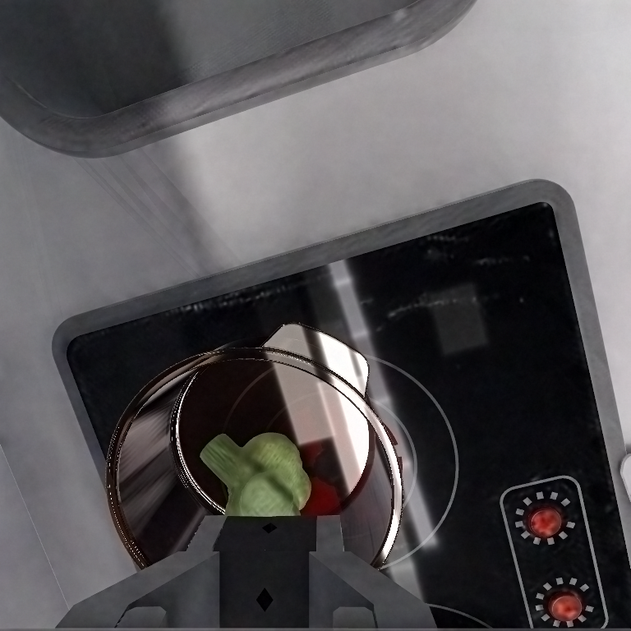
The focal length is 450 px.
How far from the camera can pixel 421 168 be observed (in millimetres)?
153

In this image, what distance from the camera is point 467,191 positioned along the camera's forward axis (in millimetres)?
153

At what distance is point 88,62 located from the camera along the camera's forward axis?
203 mm

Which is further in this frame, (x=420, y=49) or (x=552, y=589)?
(x=552, y=589)

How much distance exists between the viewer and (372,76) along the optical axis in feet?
0.488

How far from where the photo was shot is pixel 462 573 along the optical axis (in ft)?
0.566

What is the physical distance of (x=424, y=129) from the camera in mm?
150

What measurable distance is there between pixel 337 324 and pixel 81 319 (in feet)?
0.311

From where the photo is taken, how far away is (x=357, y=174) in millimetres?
154

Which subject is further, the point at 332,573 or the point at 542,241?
the point at 542,241

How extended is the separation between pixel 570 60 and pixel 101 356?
191mm

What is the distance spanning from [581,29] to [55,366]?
219mm

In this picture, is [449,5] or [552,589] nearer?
[449,5]

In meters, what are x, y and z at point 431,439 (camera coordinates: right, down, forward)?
(0.043, 0.046, 0.164)

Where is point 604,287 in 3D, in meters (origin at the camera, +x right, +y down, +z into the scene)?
(0.100, -0.010, 0.155)

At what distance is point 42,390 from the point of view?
17.6 centimetres

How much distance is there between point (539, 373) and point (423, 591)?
0.096 metres
